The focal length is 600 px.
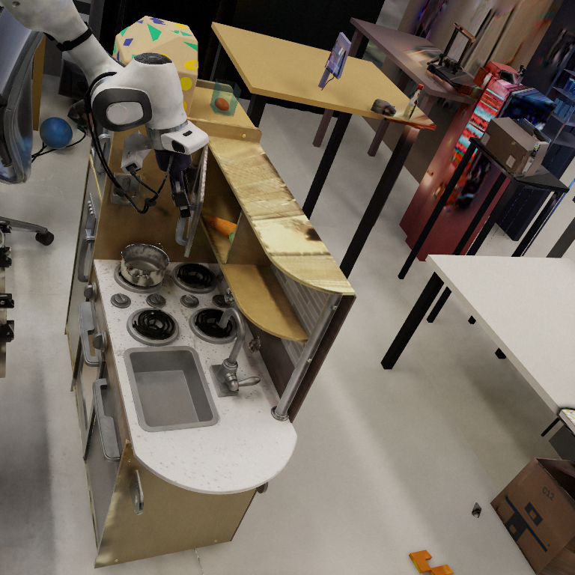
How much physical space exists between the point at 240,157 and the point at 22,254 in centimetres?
136.3

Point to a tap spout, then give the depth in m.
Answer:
(239, 345), 1.394 m

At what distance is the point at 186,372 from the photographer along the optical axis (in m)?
1.54

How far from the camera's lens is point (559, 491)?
194.8 centimetres

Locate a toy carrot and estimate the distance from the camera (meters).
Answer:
[228, 233], 1.503 meters

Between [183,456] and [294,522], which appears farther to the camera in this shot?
[294,522]

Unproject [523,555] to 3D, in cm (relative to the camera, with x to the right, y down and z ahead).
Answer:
(82.6, 93.6, 208.2)

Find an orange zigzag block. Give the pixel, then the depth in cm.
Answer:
(421, 556), 192.6 cm

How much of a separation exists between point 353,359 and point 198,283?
3.591ft

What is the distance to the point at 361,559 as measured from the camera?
1.87 metres

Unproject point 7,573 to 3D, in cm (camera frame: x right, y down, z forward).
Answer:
(-71.1, 72.8, 151.5)

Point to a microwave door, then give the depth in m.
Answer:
(193, 219), 1.368 m

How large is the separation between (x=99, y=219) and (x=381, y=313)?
1693mm

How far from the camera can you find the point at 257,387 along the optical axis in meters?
1.50

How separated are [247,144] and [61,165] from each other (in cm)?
182.2

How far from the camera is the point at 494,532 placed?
6.953 ft

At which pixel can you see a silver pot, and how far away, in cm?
[145, 263], 170.8 cm

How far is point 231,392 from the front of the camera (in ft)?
4.74

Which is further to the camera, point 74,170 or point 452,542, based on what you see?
point 74,170

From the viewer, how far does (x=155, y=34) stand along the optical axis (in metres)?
1.46

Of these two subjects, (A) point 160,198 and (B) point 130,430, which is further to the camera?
(A) point 160,198

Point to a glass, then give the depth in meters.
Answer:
[225,97], 1.603 meters

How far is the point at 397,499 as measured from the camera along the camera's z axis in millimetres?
2094
